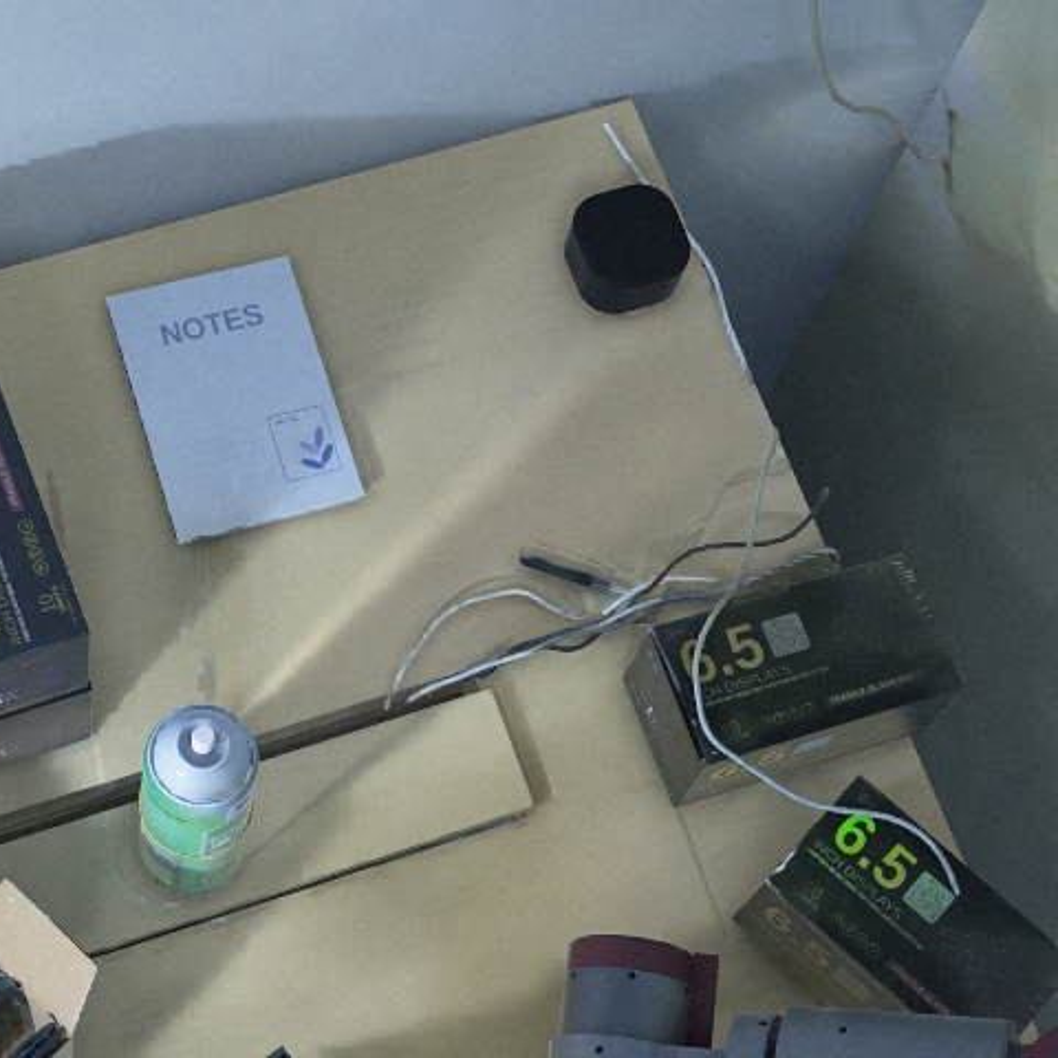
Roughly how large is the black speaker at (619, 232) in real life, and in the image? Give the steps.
True size ≈ 8.5 cm
Opposite edges: (604, 192), (649, 306)
Size in the image = √((649 − 604)² + (306 − 192)²) = 123 px
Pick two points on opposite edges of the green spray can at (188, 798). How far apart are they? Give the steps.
True size ≈ 6.7 cm
Opposite edges: (139, 793), (253, 805)
Size in the image = √((253 − 139)² + (805 − 793)²) = 115 px
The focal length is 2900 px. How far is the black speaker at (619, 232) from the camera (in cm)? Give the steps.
Distance from the camera = focal length × true size ÷ size in the image = 2900 × 8.5 ÷ 123 = 200.4 cm
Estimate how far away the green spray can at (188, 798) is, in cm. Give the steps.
Distance from the camera = focal length × true size ÷ size in the image = 2900 × 6.7 ÷ 115 = 169.0 cm
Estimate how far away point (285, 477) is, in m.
1.938
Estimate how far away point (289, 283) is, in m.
1.991
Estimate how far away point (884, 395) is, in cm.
253.4
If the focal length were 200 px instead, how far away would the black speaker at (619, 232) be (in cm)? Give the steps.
Distance from the camera = focal length × true size ÷ size in the image = 200 × 8.5 ÷ 123 = 13.8 cm
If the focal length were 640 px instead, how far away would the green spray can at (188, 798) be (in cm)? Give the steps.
Distance from the camera = focal length × true size ÷ size in the image = 640 × 6.7 ÷ 115 = 37.3 cm
